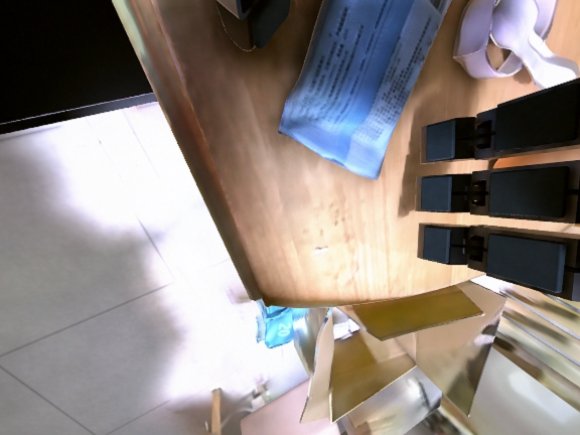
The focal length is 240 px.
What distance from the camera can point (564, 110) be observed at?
0.10m

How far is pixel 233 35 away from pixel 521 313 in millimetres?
723

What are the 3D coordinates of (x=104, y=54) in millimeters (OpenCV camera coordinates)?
(-273, -240, 354)

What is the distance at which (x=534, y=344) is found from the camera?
19.87 inches

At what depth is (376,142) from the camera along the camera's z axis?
0.15 meters

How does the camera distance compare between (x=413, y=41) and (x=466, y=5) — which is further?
(x=466, y=5)

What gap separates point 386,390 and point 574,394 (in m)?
0.95

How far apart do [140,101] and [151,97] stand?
0.98 inches

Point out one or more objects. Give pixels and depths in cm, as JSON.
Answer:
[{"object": "teal packet", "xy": [277, 318], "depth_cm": 58.5}, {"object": "blue wipes pack", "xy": [364, 74], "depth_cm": 12.9}]

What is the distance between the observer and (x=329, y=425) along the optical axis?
1.25 meters

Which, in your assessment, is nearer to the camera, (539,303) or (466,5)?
(466,5)

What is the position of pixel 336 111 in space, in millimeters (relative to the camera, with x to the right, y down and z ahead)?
(27, -60, 134)

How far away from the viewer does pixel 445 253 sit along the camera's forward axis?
146 millimetres

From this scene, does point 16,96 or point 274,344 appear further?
point 274,344

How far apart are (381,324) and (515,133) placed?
0.767 ft

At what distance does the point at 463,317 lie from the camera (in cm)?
28.9

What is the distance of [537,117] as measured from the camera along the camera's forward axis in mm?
104

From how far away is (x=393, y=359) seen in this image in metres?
0.57
